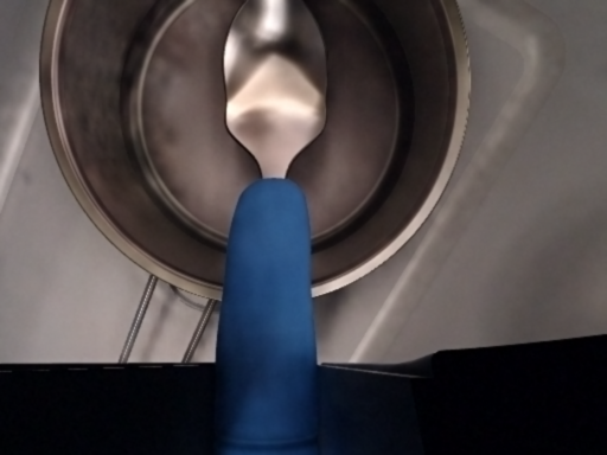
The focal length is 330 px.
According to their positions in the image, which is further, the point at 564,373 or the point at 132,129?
the point at 132,129

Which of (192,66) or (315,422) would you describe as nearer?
(315,422)

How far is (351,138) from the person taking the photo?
0.340 ft

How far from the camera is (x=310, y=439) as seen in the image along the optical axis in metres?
0.067

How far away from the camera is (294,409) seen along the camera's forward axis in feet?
0.218

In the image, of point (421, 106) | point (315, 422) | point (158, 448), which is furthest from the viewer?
point (421, 106)

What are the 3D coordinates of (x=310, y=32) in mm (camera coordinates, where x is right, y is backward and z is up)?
(2, -90, 54)

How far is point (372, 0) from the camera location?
0.093 metres

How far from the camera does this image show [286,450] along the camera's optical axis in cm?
6.5

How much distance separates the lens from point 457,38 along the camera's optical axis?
72 millimetres

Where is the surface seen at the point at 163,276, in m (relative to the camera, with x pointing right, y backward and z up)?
(-0.035, -0.082, -0.012)

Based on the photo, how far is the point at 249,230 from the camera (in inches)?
2.90

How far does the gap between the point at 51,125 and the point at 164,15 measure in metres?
0.047

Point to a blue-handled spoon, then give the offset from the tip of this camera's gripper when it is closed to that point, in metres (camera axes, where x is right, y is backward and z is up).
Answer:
[272, 216], offset (0.002, 0.005, 0.039)

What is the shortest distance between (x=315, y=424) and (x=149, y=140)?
0.093 meters

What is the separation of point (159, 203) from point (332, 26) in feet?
0.249

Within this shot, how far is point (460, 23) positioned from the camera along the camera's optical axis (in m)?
0.071

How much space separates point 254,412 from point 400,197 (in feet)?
0.213
